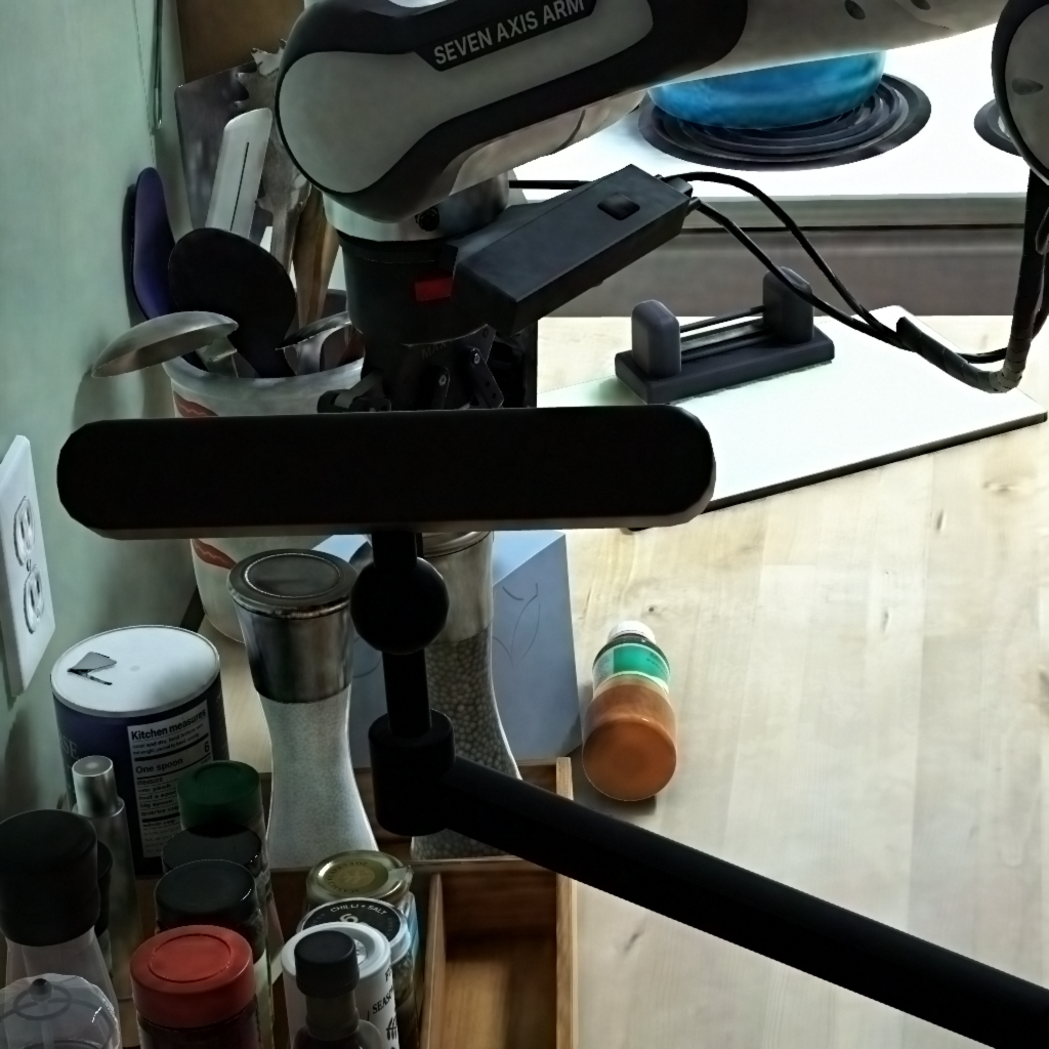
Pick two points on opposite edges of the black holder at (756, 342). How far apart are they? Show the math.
Actual size ≈ 13.7 cm
Edges: (614, 362), (813, 312)
Size in pixels = √((813 - 614)² + (362 - 312)²) = 205 px
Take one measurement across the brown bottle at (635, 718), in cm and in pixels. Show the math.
Actual size ≈ 4.9 cm
Edges: (585, 718), (675, 718)
Size in pixels = 675 - 585 = 90 px
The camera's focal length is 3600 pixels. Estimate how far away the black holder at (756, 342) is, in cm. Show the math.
Distance from the camera = focal length · actual size / size in pixels = 3600 · 13.7 / 205 = 240.6 cm
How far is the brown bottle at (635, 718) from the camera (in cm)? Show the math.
Distance from the camera = focal length · actual size / size in pixels = 3600 · 4.9 / 90 = 196.0 cm
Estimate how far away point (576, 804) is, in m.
0.998
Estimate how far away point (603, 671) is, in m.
2.005
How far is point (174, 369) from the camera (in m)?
2.069
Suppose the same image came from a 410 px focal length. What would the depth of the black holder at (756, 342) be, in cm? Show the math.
Distance from the camera = focal length · actual size / size in pixels = 410 · 13.7 / 205 = 27.4 cm
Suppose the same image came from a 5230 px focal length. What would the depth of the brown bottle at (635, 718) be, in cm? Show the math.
Distance from the camera = focal length · actual size / size in pixels = 5230 · 4.9 / 90 = 284.7 cm
